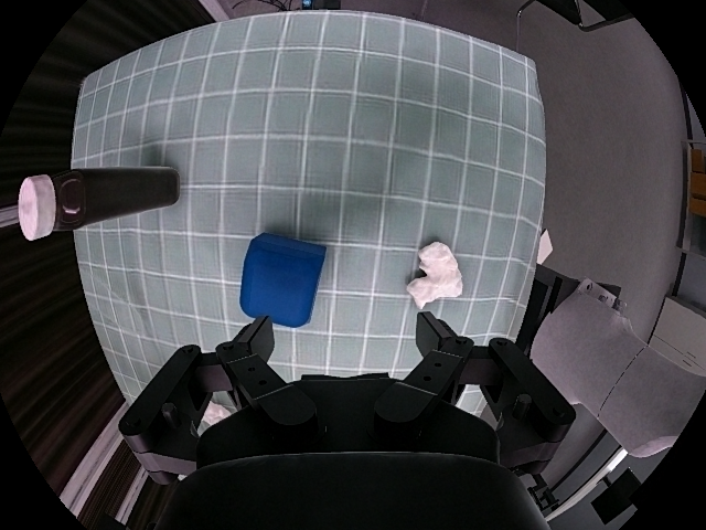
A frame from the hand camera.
how far between the crumpled tissue at x=442, y=268 and the dark bottle at x=157, y=187
Give it in centimeters. Answer in JSON.
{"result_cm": 27.2}

Compare the depth of the spot at pixel x=448, y=347 and the dark bottle at x=157, y=187. Which is farther? Answer in JSON.
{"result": "dark bottle at x=157, y=187"}

Now determine: the crumpled tissue at x=442, y=268 or the blue block at x=288, y=284, which is farther from the camera? Answer in JSON.
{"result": "crumpled tissue"}

Looking at this photo, what's the depth of the spot at pixel x=281, y=279 (centimeters)? Answer in JSON.
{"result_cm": 18.6}

